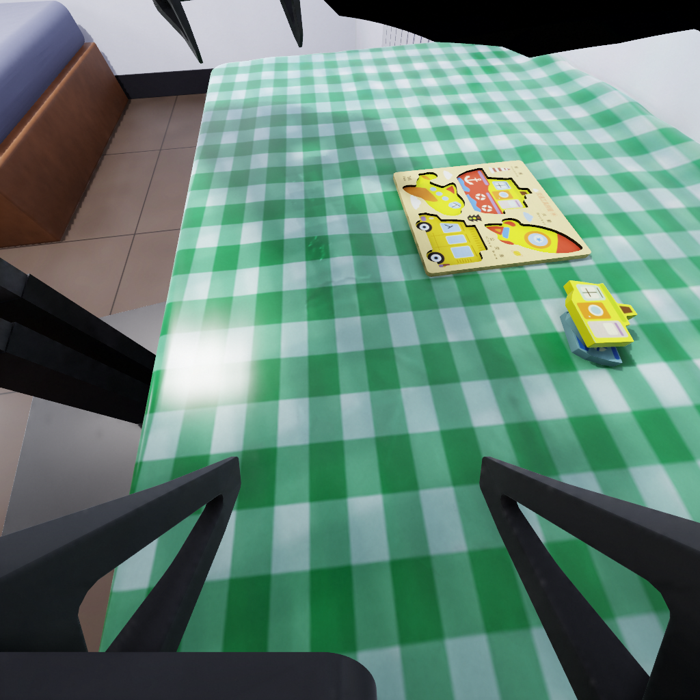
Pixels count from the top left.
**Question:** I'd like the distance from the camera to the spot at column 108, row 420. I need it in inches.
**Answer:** 25.5in.

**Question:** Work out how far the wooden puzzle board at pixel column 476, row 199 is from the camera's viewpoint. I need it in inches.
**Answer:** 12.6in.

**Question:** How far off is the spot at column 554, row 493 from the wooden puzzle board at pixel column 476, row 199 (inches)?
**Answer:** 13.8in.

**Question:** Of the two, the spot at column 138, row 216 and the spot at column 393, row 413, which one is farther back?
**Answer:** The spot at column 138, row 216.

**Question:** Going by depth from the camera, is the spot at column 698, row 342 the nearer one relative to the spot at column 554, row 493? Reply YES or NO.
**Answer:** NO.

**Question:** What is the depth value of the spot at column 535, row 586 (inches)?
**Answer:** 3.0in.

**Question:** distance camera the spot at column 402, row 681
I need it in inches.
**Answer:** 5.6in.

